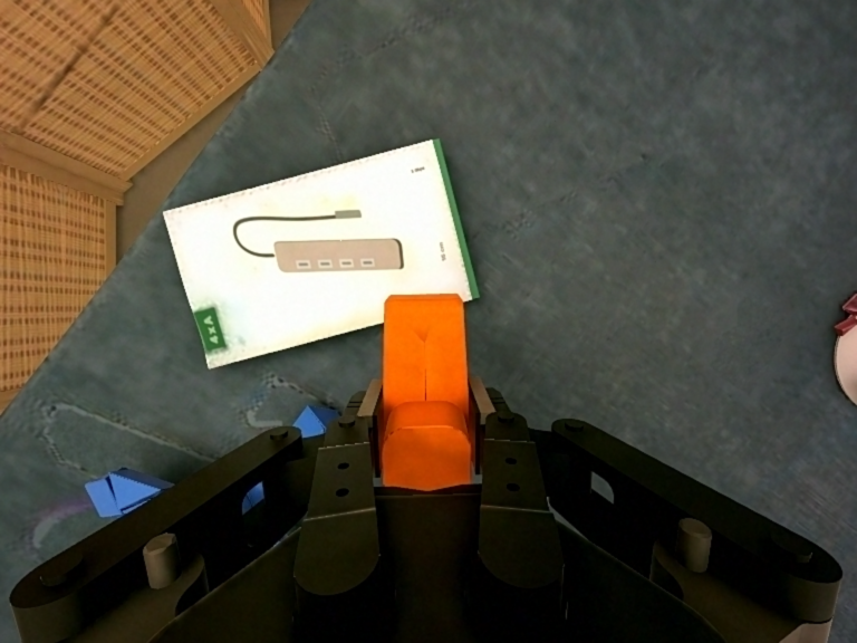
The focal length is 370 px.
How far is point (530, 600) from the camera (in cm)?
4.8
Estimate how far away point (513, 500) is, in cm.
6.8
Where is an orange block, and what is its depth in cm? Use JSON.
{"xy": [434, 324], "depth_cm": 14.0}
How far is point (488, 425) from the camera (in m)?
0.106
